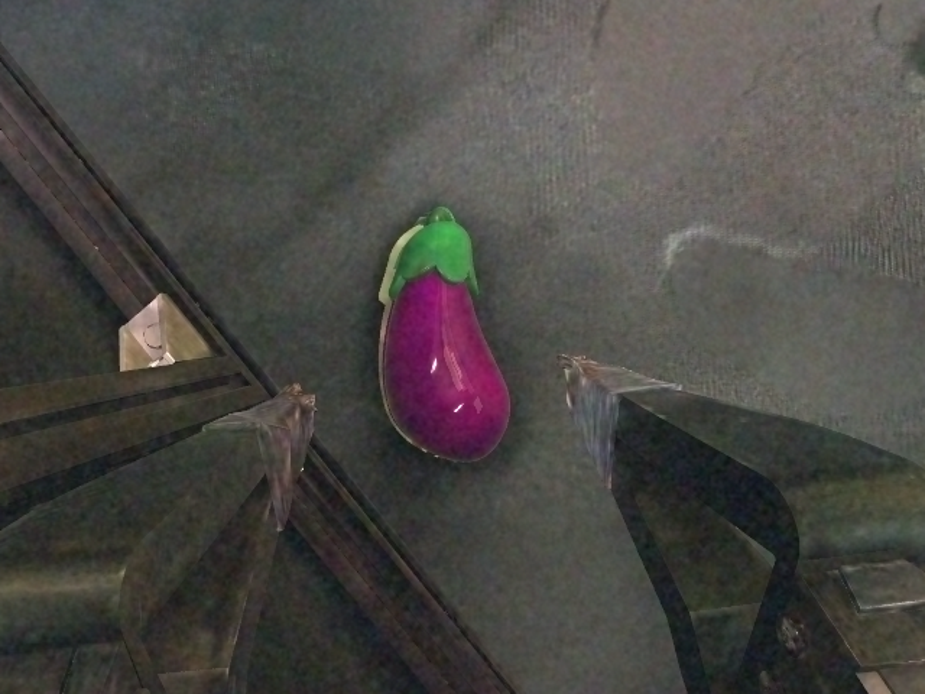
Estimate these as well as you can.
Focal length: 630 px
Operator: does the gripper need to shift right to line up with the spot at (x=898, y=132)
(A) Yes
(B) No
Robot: A
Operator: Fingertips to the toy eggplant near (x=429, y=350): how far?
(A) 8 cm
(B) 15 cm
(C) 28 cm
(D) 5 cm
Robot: D
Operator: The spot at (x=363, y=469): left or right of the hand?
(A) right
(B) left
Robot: B
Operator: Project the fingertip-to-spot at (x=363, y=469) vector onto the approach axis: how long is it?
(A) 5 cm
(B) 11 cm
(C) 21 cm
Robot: A
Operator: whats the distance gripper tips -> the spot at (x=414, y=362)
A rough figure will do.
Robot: 5 cm
